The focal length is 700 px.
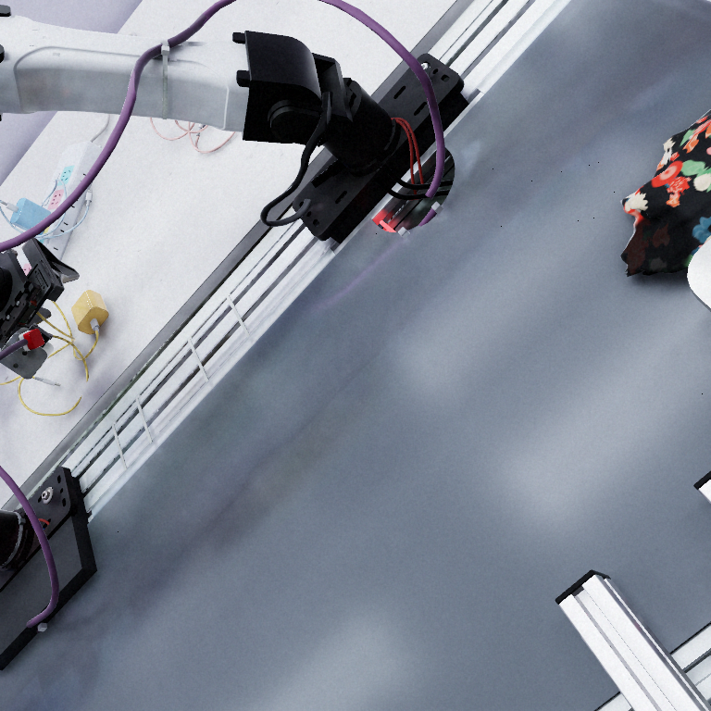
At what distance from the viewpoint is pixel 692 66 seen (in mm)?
527

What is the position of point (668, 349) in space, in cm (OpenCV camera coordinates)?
(20.7, -0.4, 46.5)

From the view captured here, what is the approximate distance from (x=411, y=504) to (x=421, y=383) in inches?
3.88

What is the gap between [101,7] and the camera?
4.088 feet

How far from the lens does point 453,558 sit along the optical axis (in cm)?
50.7

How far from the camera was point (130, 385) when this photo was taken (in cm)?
87.9

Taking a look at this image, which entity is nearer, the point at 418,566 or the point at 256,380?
the point at 418,566

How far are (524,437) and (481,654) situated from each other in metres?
0.150

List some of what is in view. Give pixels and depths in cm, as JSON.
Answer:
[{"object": "yellow plug", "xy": [86, 319], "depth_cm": 91.3}]

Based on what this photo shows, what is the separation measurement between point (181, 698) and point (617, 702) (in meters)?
0.381

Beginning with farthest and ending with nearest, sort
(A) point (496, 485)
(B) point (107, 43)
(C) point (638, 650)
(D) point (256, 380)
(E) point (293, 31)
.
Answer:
(E) point (293, 31) → (D) point (256, 380) → (B) point (107, 43) → (A) point (496, 485) → (C) point (638, 650)

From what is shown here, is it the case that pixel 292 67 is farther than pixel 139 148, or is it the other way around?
pixel 139 148

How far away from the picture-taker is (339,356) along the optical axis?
64.6 cm

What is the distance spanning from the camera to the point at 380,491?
0.565 meters

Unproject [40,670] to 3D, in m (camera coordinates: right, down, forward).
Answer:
(-0.338, 0.338, 0.753)

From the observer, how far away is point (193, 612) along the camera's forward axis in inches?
25.39

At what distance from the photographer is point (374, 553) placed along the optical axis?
1.800 ft

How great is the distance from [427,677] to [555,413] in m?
0.205
